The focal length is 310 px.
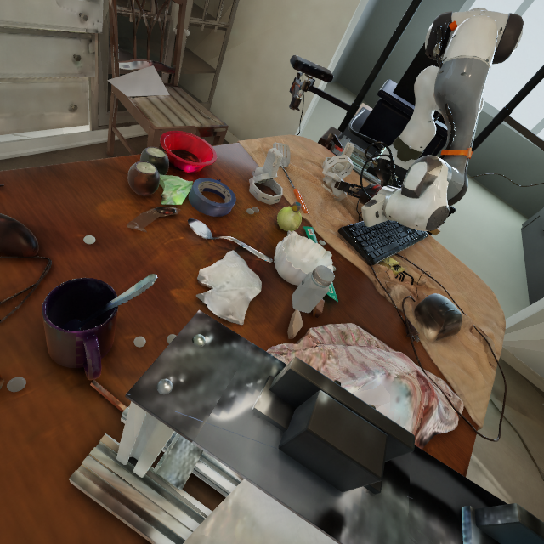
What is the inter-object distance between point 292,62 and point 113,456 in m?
1.12

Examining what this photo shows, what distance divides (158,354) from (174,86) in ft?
6.21

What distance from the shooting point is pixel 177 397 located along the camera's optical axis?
0.710 feet

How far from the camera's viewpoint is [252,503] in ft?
1.25

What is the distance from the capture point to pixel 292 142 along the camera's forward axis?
46.90 inches

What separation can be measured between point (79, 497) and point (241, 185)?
29.17 inches

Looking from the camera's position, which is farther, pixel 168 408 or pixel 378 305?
pixel 378 305

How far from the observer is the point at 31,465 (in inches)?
14.23

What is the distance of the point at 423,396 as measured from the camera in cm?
55.9

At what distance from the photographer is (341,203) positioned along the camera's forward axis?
3.388ft

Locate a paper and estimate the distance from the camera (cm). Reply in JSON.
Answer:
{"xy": [145, 79], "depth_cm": 165.8}

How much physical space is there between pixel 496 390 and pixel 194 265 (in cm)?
223.9

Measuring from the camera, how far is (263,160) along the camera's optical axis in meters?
1.00

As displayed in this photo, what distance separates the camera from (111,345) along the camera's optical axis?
0.47m

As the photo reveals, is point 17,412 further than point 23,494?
Yes

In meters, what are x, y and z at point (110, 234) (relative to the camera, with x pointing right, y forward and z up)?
(-0.311, 0.606, 0.073)

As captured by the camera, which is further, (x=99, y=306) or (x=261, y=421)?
(x=99, y=306)

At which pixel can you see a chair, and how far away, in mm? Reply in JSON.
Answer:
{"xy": [151, 110], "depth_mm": 1572}

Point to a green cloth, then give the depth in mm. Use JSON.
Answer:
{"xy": [171, 184], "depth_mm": 738}

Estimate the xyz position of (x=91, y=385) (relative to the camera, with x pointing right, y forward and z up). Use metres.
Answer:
(-0.247, 0.430, -0.155)
